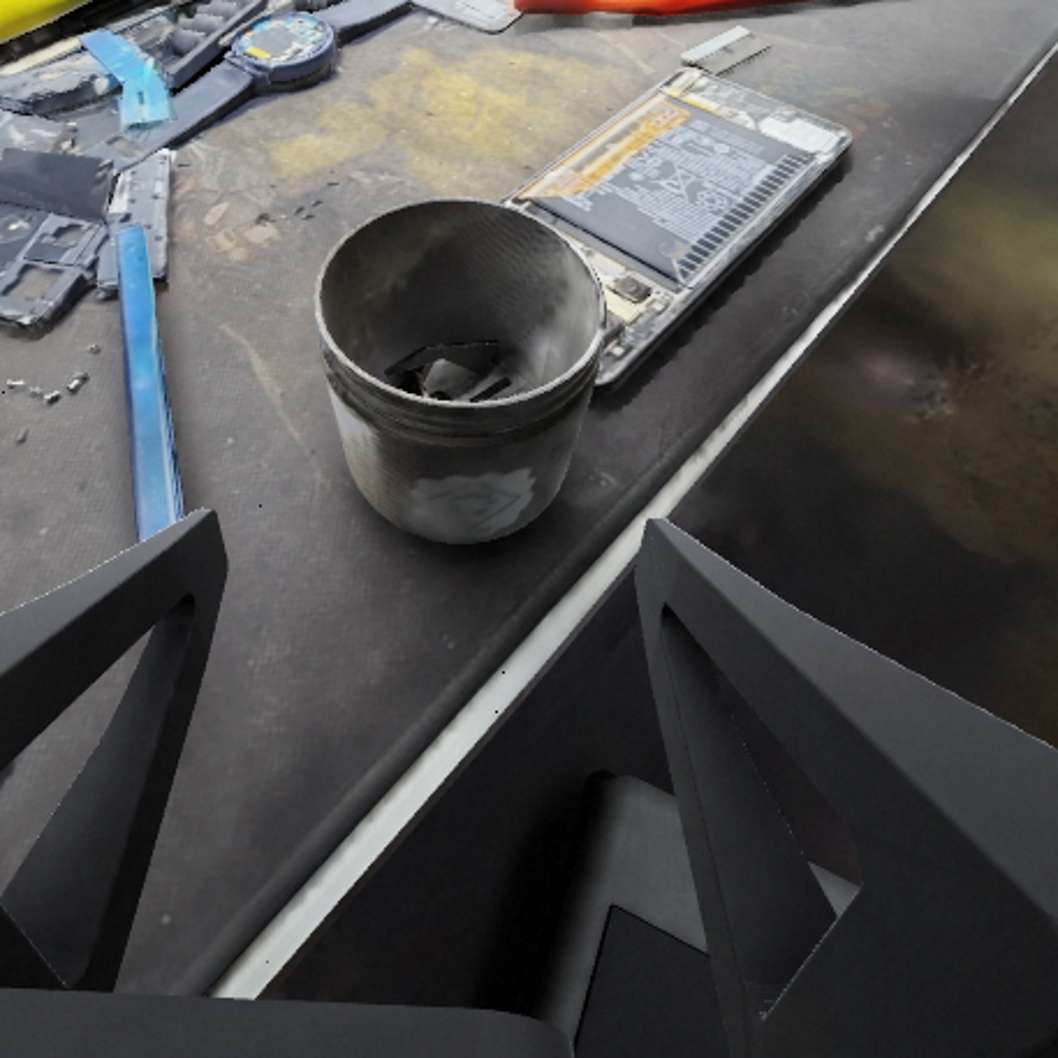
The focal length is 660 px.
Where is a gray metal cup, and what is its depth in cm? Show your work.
Pixel: (464, 267)
Edges: (460, 196), (460, 543)
Size in pixels = 543 - 196 = 347 px
Actual size ~ 7.8 cm
Depth = focal length * actual size / size in pixels = 660 * 7.8 / 347 = 14.8 cm
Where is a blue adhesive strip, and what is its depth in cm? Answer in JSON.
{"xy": [133, 65], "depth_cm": 27.0}
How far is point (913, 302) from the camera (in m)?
1.458
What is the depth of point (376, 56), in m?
0.289
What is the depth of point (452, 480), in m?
0.132
